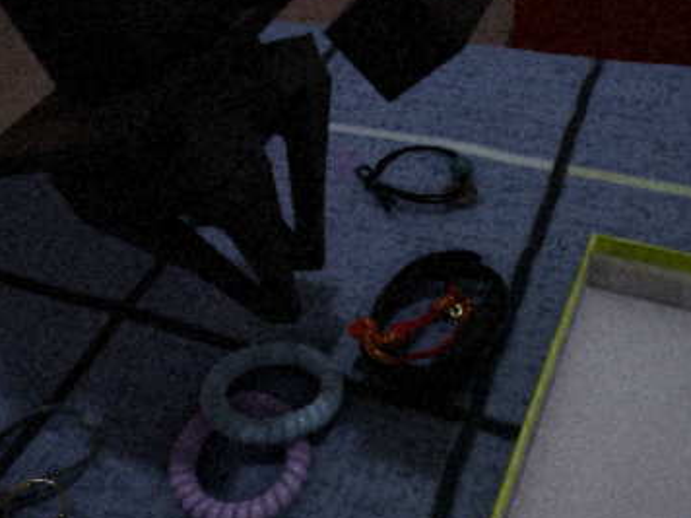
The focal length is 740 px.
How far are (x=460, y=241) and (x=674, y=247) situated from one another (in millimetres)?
99

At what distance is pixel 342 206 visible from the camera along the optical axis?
1.272ft

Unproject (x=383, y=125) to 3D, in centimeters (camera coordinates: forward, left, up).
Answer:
(42.8, -2.2, 7.7)

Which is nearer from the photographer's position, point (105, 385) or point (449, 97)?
point (105, 385)

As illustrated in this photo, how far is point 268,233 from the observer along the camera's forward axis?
221 millimetres

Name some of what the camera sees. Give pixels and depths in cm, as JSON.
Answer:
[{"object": "black hair tie", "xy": [462, 173], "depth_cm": 38.2}, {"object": "light blue coil hair tie", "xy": [329, 398], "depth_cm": 28.9}, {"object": "purple coil hair tie", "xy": [228, 513], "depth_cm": 26.6}]

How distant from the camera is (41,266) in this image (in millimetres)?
377

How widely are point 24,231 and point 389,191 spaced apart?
0.193 m

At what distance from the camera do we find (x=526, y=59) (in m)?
0.456

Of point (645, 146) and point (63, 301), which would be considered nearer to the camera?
point (63, 301)

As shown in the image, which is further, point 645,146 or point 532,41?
point 532,41

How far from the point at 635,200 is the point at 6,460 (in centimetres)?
30.5

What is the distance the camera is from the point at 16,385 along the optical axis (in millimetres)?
327

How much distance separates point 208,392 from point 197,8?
151 millimetres

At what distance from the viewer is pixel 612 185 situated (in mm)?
374

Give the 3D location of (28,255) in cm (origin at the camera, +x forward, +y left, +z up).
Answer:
(38.4, 16.1, 0.2)

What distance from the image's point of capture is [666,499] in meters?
0.258

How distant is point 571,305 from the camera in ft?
0.927
